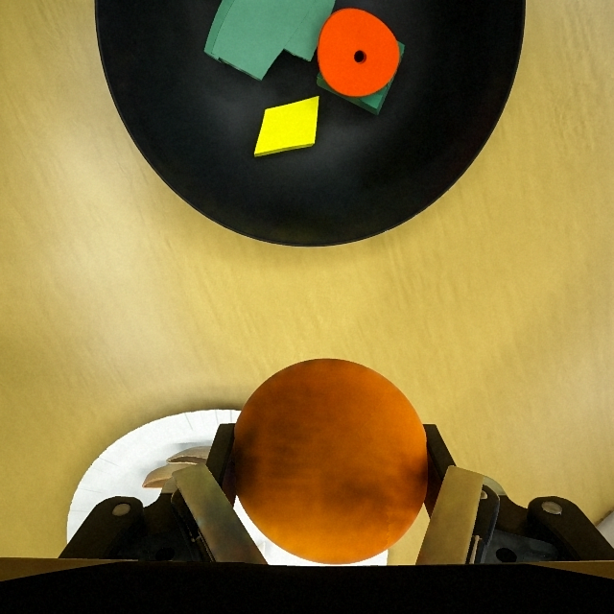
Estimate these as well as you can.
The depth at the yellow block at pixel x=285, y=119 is 10 inches.
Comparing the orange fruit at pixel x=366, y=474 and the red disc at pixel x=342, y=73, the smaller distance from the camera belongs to the orange fruit.
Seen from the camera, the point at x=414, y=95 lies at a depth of 10 inches.
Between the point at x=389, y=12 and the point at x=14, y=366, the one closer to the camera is the point at x=389, y=12.
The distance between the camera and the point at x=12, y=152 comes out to 11 inches.
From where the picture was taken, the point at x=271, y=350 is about 13 inches away.
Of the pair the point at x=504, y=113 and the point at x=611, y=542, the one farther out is the point at x=611, y=542.
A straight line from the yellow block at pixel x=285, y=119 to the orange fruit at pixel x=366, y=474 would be 7 inches long.
